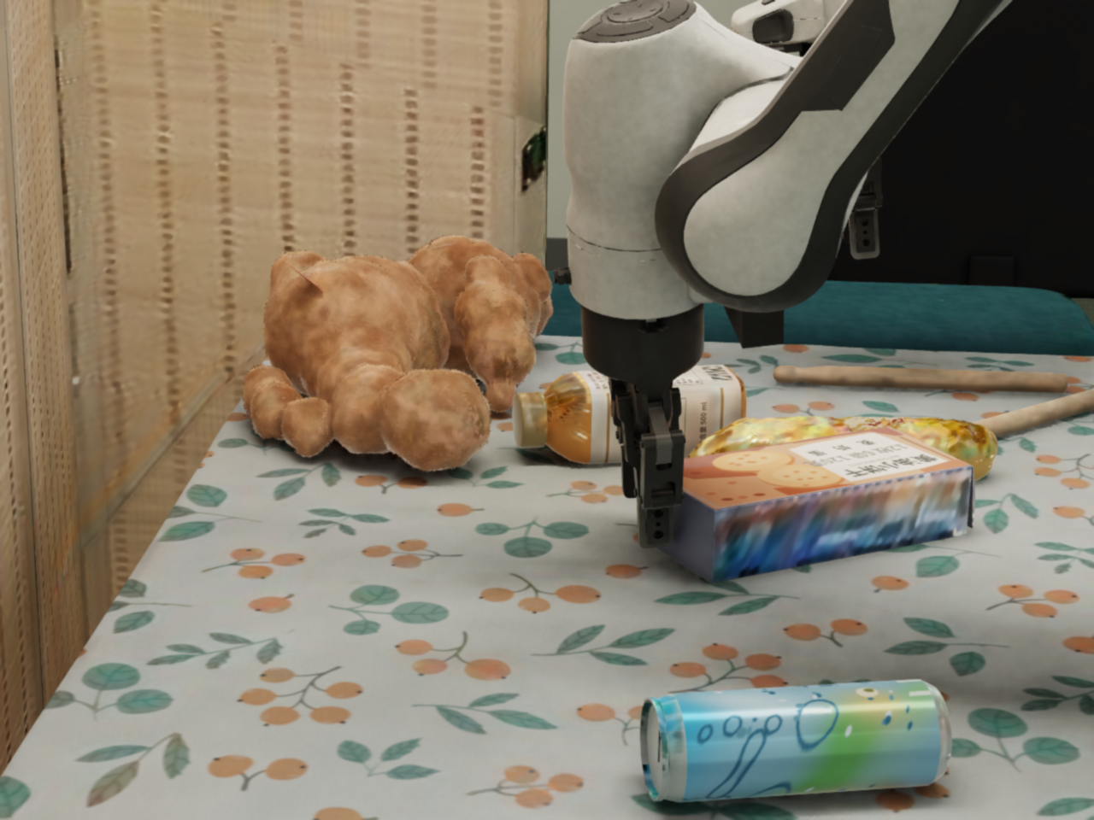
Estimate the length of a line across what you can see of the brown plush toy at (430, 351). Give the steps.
Actual size ≈ 20.7 cm
Opposite edges: (262, 330), (534, 364)
Apparent size = √((534 - 262)² + (364 - 330)²) = 274 px
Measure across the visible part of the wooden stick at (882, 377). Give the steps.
Actual size ≈ 23.6 cm
Opposite edges: (772, 374), (1067, 383)
Apparent size = √((1067 - 772)² + (383 - 374)²) = 295 px
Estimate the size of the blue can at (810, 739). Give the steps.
Actual size ≈ 15.4 cm
Opposite edges: (640, 749), (951, 731)
Apparent size = √((951 - 640)² + (749 - 731)²) = 312 px
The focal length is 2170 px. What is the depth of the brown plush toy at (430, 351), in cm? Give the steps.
Distance from the camera = focal length · actual size / apparent size = 2170 · 20.7 / 274 = 163.9 cm
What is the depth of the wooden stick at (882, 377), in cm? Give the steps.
Distance from the camera = focal length · actual size / apparent size = 2170 · 23.6 / 295 = 173.6 cm
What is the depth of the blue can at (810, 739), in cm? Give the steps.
Distance from the camera = focal length · actual size / apparent size = 2170 · 15.4 / 312 = 107.1 cm
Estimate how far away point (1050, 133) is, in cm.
278.2
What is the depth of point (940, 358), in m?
1.840
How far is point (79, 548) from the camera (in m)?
2.279
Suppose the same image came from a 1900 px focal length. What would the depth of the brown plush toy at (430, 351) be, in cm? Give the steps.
Distance from the camera = focal length · actual size / apparent size = 1900 · 20.7 / 274 = 143.5 cm
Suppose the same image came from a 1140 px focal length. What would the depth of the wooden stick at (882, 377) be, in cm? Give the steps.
Distance from the camera = focal length · actual size / apparent size = 1140 · 23.6 / 295 = 91.2 cm
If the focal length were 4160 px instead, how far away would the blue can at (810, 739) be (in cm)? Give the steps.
Distance from the camera = focal length · actual size / apparent size = 4160 · 15.4 / 312 = 205.3 cm
